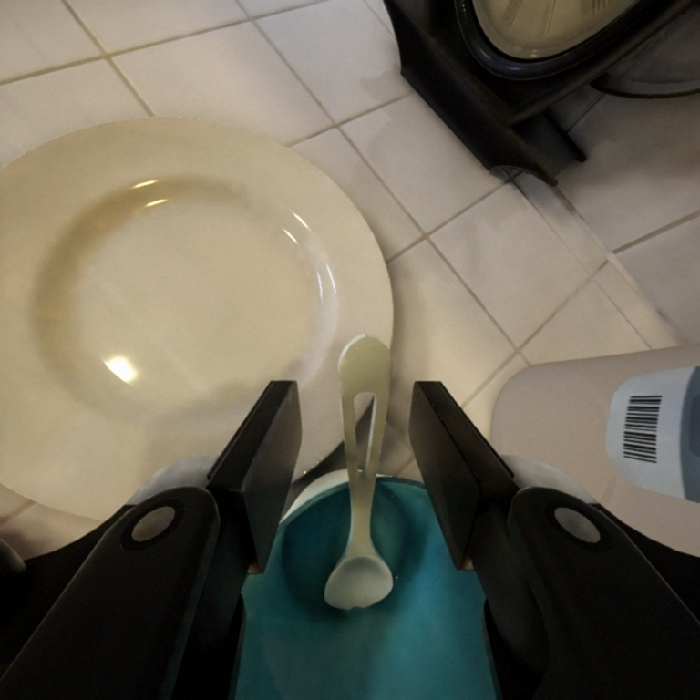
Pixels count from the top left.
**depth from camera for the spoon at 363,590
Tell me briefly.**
The spoon at 363,590 appears at a camera distance of 123 millimetres.

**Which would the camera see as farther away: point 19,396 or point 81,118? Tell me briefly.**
As for point 19,396 and point 81,118, the farther away is point 81,118.

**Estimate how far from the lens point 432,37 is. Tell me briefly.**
The camera is separated from point 432,37 by 180 millimetres.

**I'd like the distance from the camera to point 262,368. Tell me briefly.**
The depth of point 262,368 is 136 millimetres.

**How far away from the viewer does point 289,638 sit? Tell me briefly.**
Point 289,638 has a depth from the camera of 102 millimetres.

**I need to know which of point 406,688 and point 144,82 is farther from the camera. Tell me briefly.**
Between point 406,688 and point 144,82, the greater distance from the camera belongs to point 144,82.

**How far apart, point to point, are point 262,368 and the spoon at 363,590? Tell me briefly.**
The Euclidean distance from point 262,368 to the spoon at 363,590 measures 127 millimetres.

